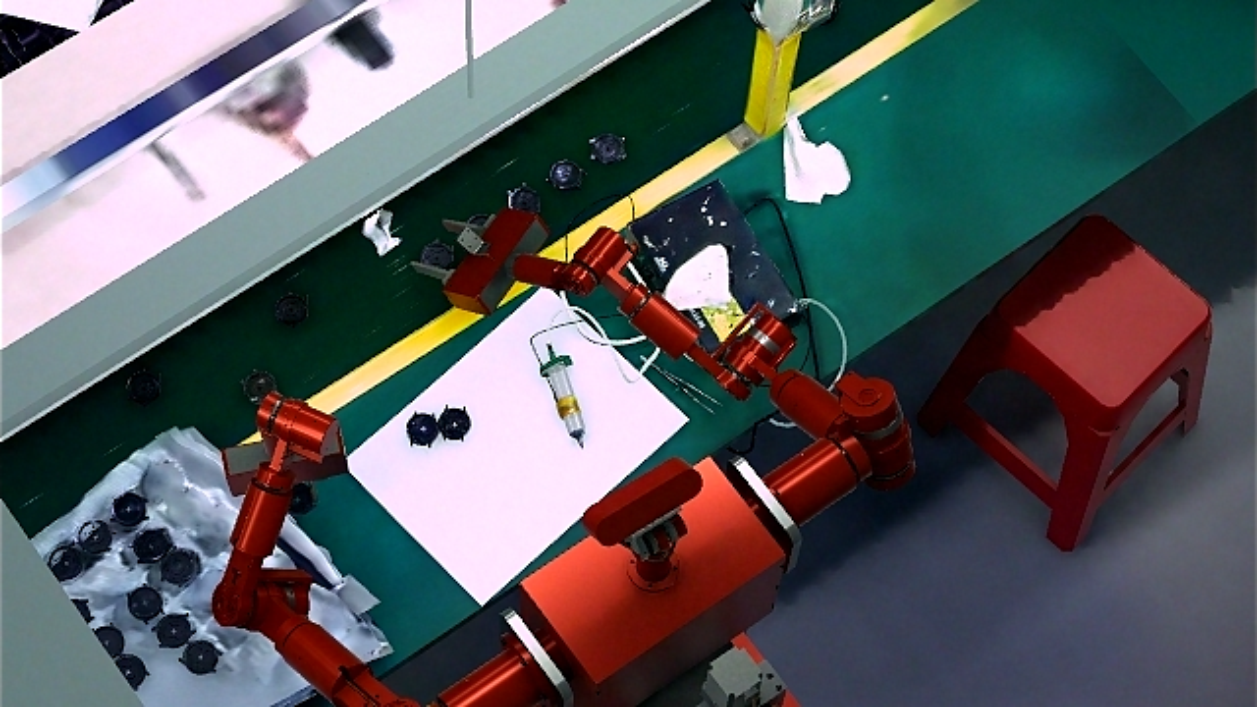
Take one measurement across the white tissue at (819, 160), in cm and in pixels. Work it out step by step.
Actual size ≈ 9.2 cm
Opposite edges: (784, 160), (844, 160)
Size in the image = 844 - 784 = 60 px
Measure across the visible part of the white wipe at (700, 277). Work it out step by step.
Actual size ≈ 8.8 cm
Opposite edges: (670, 281), (728, 274)
Size in the image = √((728 - 670)² + (281 - 274)²) = 58 px
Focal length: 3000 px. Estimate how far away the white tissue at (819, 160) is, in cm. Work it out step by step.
Distance from the camera = focal length · actual size / size in the image = 3000 · 9.2 / 60 = 460.0 cm
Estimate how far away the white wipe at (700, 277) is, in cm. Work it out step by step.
Distance from the camera = focal length · actual size / size in the image = 3000 · 8.8 / 58 = 455.2 cm
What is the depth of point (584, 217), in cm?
457.3
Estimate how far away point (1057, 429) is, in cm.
525.2
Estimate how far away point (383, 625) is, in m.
4.290
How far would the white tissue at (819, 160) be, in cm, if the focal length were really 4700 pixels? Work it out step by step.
Distance from the camera = focal length · actual size / size in the image = 4700 · 9.2 / 60 = 720.7 cm
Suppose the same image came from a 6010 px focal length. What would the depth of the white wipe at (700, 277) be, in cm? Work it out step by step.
Distance from the camera = focal length · actual size / size in the image = 6010 · 8.8 / 58 = 911.9 cm
